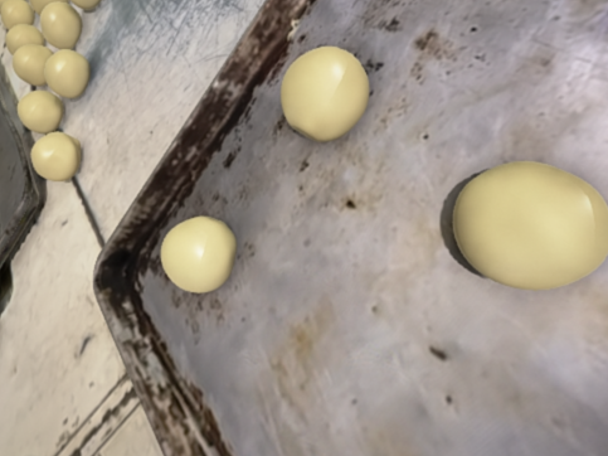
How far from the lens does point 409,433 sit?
168 mm

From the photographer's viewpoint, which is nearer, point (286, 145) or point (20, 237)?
point (286, 145)

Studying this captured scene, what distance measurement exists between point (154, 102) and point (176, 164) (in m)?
0.119

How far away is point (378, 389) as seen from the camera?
178 mm

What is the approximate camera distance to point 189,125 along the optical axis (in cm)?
25.7

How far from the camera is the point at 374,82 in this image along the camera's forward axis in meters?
0.207

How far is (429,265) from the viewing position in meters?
0.174

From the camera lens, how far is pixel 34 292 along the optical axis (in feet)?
1.278

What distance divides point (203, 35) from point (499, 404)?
37.9 centimetres

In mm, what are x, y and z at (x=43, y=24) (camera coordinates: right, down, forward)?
(-356, -278, 427)

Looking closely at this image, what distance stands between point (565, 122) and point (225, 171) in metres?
0.218

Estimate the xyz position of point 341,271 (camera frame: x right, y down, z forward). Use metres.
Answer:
(0.024, 0.027, 0.198)

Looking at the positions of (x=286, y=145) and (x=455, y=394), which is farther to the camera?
(x=286, y=145)

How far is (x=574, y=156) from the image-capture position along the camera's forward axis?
0.152 metres

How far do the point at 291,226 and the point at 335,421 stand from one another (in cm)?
12.4

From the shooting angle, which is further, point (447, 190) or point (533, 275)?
point (447, 190)

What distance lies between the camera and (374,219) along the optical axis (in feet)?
0.632
